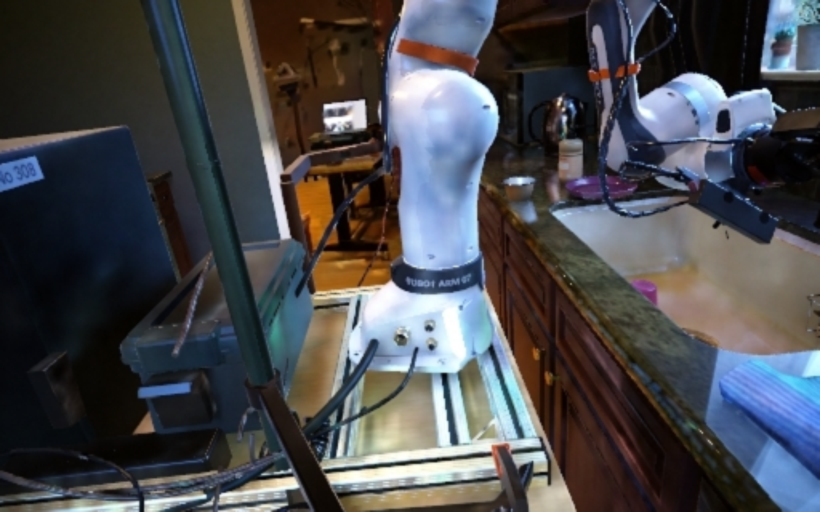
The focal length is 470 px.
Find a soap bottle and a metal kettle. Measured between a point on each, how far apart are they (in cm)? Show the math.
Soap bottle: at (570, 160), depth ≈ 136.7 cm
Metal kettle: at (551, 127), depth ≈ 172.6 cm
Gap in the image plane ≈ 20.3 cm
Depth gap = 172.6 - 136.7 = 35.9 cm
Total distance = √(gap in the image plane² + depth gap²) = √(20.3² + 35.9²) = 41.2 cm
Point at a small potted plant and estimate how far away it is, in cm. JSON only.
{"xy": [783, 40], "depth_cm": 108.9}
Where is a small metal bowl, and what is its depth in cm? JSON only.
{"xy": [518, 194], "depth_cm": 126.3}
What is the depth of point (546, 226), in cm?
108.0
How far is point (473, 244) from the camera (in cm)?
64.3
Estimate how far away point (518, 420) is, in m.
0.575
